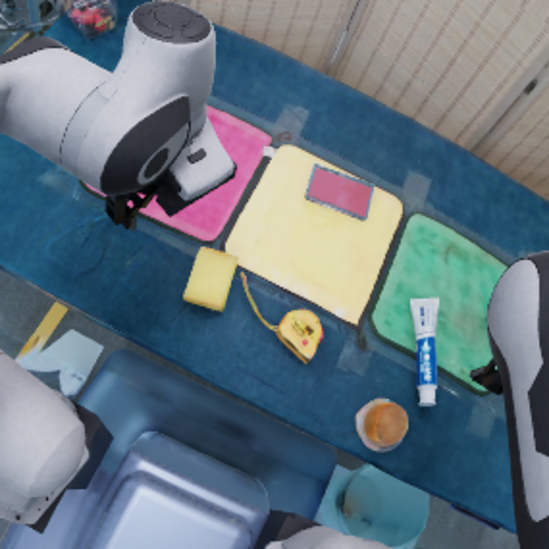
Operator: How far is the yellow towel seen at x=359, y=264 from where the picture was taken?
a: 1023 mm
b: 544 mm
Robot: a
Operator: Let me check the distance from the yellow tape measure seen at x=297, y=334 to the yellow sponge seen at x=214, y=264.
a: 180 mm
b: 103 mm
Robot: a
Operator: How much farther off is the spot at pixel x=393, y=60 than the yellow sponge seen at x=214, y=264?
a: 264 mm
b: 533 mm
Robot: b
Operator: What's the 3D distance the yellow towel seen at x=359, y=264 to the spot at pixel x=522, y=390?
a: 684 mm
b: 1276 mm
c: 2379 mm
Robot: a
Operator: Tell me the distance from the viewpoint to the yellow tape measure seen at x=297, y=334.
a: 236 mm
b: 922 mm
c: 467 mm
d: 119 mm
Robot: b
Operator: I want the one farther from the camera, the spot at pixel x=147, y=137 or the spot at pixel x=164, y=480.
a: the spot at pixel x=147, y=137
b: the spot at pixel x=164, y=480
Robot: b
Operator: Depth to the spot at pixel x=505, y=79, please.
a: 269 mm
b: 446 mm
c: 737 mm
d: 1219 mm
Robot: d
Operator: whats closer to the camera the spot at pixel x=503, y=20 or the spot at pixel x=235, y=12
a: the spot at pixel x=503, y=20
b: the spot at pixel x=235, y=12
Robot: a
